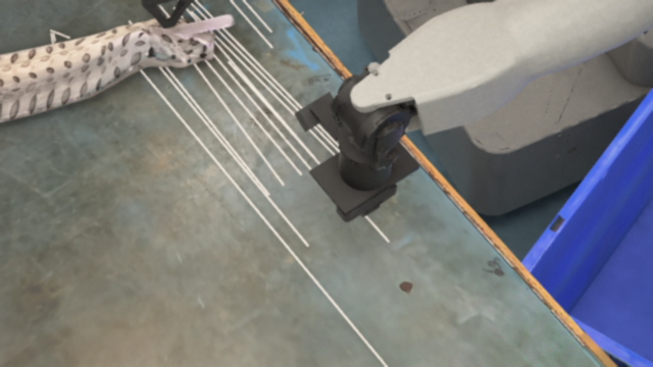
[INFO] estimated 3D distance, the spot at pixel [45, 360] to the spot at pixel [192, 253]: 0.21 meters.
[INFO] measured depth of the spot at pixel [257, 202]: 2.07 meters.
[INFO] distance camera to the spot at pixel [515, 90]: 1.85 meters.
[INFO] which farther the spot at pixel [590, 129] or the spot at pixel [136, 335]: The spot at pixel [590, 129].
[INFO] lens-to-spot at pixel [280, 173] distance: 2.09 meters.
[INFO] the spot at pixel [515, 90]–the spot at pixel [590, 129] distance: 1.04 meters.
